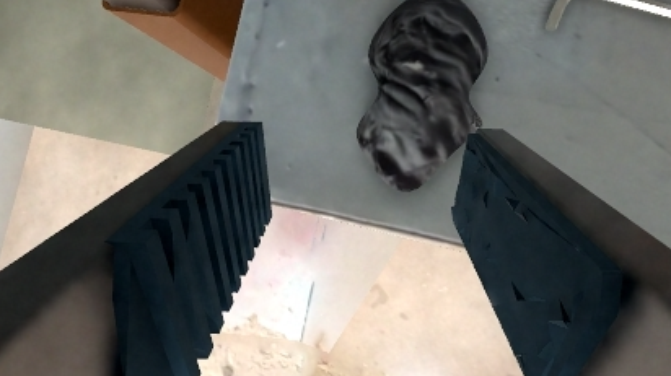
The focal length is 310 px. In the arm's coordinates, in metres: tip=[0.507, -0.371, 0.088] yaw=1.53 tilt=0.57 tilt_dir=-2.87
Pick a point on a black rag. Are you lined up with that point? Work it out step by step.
Black rag: at (435, 39)
Spot straight below the gripper: (398, 191)
Offset right in the image ≈ 0.023 m
Offset up in the image ≈ 0.097 m
Image right, in the arm's axes = (cos(yaw), sin(yaw)) = (cos(1.53), sin(1.53)) = (0.041, 0.999)
Image up, in the arm's axes = (-sin(yaw), cos(yaw)) = (-0.999, 0.041)
Move = offset right × image right + offset up × image up = 0.023 × (0.041, 0.999) + 0.097 × (-0.999, 0.041) = (-0.096, 0.027) m
Target = tip + move = (0.507, -0.371) + (-0.096, 0.027) = (0.411, -0.344) m
Length of the move = √((-0.096)² + 0.027²) = 0.100 m
Lined up (within 0.02 m)? 0.100 ≥ 0.02, so no
